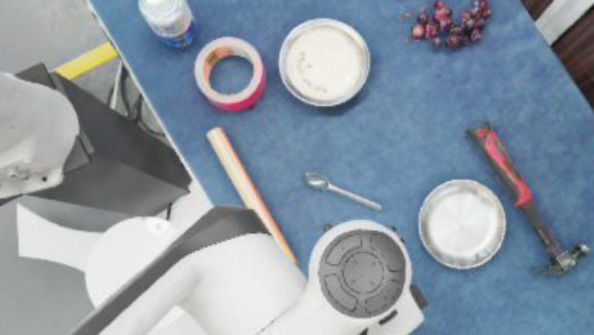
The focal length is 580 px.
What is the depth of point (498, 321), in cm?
91.6
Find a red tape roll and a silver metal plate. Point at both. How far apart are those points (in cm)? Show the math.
Red tape roll: at (254, 88), depth ~ 87.1 cm
Silver metal plate: at (444, 229), depth ~ 91.9 cm
Difference across the image ~ 36.0 cm
Depth difference = 91.9 - 87.1 = 4.8 cm
Distance = sqrt(difference across the image**2 + depth difference**2) = sqrt(36.0**2 + 4.8**2) = 36.3 cm
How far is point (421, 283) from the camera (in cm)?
91.2
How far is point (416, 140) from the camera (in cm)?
92.7
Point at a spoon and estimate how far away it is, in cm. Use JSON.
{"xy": [313, 183], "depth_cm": 91.0}
